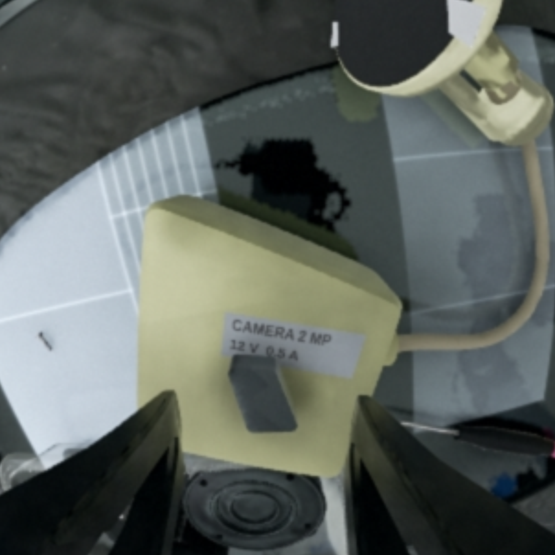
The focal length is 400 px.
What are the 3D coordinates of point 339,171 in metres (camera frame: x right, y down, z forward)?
(0.025, -0.042, 0.154)

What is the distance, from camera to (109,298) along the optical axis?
169mm

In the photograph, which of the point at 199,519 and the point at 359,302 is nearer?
the point at 359,302

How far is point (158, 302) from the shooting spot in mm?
108

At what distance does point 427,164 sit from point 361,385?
9.6 centimetres

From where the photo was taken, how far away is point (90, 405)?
0.184 metres

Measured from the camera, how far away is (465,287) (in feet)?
0.547

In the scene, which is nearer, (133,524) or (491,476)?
(133,524)

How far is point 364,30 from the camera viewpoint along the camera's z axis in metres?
0.116

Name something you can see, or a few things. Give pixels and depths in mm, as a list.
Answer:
- screwdriver [524,447]: 177 mm

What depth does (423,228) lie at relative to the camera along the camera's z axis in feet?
0.526

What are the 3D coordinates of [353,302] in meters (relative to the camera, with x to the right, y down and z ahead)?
(0.021, 0.007, 0.108)

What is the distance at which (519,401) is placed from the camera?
18.4 centimetres

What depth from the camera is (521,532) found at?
0.125 feet

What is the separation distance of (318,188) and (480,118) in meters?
0.072

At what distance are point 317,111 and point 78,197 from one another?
0.107 meters

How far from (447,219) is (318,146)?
62 mm

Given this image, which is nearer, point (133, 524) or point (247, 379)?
point (133, 524)
